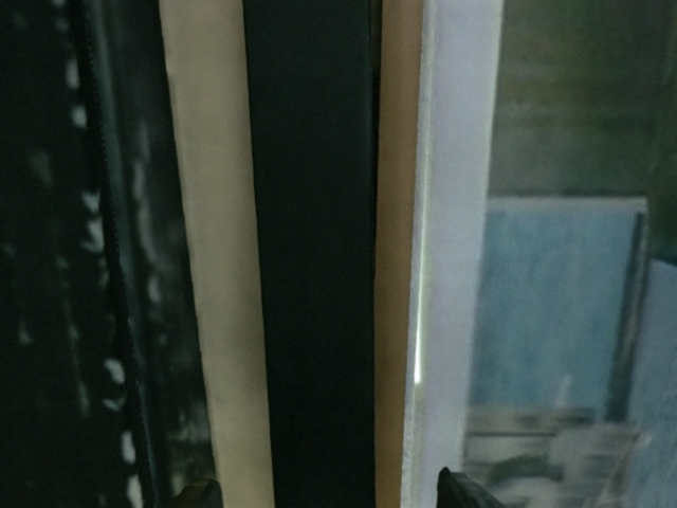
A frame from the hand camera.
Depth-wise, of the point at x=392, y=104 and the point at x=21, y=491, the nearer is the point at x=392, y=104.
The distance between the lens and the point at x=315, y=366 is 13 cm.
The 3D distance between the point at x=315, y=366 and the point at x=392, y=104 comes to 5 cm.
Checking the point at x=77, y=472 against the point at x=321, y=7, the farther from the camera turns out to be the point at x=77, y=472.
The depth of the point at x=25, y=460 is 18 cm.
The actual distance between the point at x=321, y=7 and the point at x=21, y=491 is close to 14 cm.
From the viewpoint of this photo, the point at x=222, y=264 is 16 cm away.
